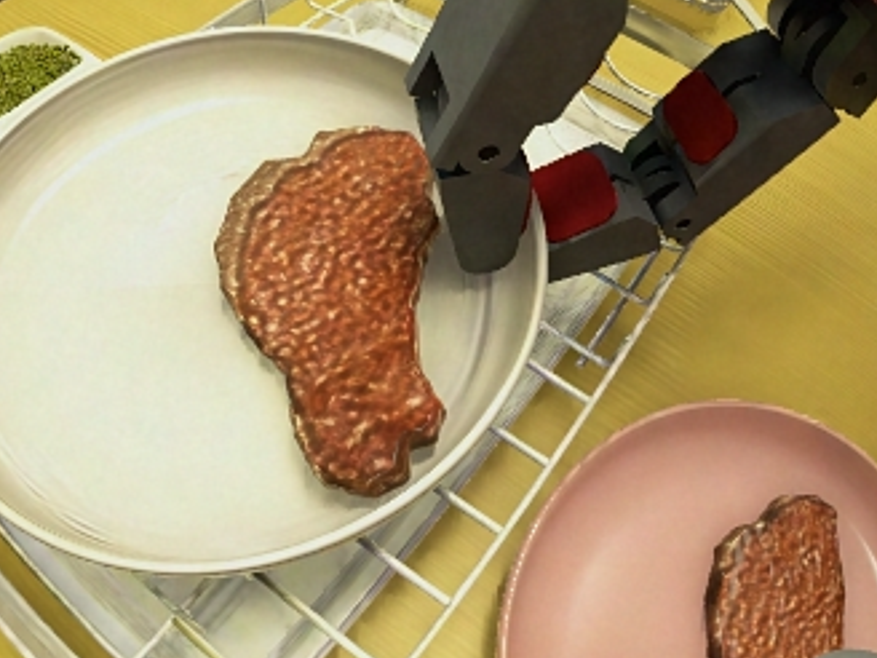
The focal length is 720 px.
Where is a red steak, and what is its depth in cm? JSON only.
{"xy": [354, 397], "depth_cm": 20.2}
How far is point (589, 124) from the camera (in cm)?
39.6
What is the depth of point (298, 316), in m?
0.225
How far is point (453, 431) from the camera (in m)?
0.207
